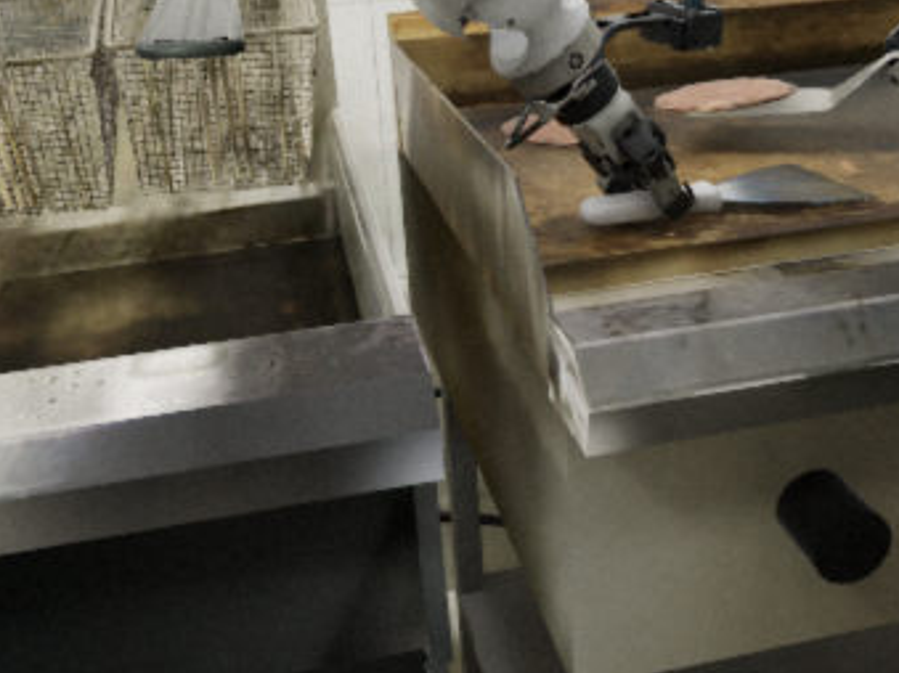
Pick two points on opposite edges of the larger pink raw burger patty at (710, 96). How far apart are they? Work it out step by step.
Actual span ≈ 13.5 cm
Opposite edges: (655, 104), (795, 86)
Apparent span = √((795 - 655)² + (104 - 86)²) = 141 px
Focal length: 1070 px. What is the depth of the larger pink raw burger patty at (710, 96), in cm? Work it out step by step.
Depth = focal length × actual span / apparent span = 1070 × 13.5 / 141 = 102.4 cm
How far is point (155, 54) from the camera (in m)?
0.509
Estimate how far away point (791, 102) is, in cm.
103.8
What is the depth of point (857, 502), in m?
0.707
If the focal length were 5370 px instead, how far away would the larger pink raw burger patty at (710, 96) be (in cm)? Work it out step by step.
Depth = focal length × actual span / apparent span = 5370 × 13.5 / 141 = 514.1 cm
